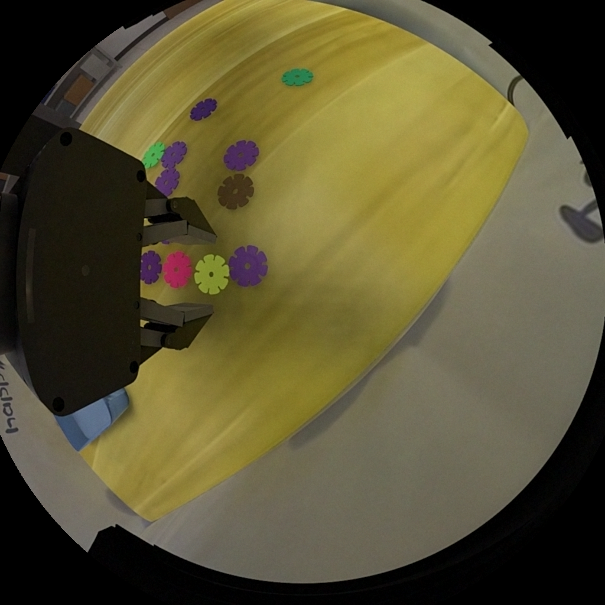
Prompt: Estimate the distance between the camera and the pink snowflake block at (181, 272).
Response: 18 centimetres

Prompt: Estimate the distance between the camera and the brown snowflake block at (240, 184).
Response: 16 centimetres

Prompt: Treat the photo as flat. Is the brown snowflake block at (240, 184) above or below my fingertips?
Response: above

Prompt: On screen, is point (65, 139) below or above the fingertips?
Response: above

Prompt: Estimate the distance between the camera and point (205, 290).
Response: 18 centimetres

